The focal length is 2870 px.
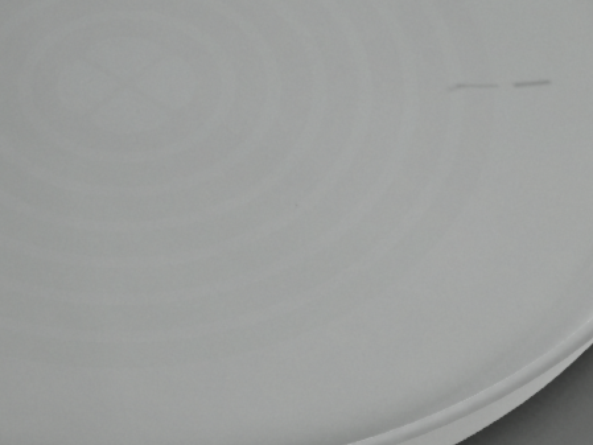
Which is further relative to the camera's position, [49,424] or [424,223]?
[424,223]

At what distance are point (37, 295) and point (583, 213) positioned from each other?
82mm

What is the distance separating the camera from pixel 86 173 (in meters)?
0.428

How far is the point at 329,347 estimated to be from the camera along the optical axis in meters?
0.406

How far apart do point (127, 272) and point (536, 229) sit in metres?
0.061

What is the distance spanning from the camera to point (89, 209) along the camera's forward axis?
0.423 metres

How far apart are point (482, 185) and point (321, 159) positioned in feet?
0.080

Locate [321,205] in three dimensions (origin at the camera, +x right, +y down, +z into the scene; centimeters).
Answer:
(0.4, -0.3, 42.5)

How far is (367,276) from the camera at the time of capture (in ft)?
1.364

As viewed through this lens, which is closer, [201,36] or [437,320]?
[437,320]

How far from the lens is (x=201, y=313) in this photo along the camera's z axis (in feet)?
1.345

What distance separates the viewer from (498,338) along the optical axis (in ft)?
1.340

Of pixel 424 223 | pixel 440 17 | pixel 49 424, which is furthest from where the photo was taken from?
pixel 440 17

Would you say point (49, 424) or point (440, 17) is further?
point (440, 17)

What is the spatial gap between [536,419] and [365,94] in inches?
2.55

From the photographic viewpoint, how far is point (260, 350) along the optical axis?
406mm

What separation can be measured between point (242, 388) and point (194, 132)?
0.165ft

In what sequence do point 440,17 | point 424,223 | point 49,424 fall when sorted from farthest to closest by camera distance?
1. point 440,17
2. point 424,223
3. point 49,424

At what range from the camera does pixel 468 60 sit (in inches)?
17.60

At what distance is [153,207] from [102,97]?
25mm

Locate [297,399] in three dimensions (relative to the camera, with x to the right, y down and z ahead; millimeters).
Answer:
(0, 25, 400)

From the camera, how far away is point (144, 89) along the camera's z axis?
0.440m

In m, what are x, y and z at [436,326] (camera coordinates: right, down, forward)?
(0.020, 0.015, 0.410)
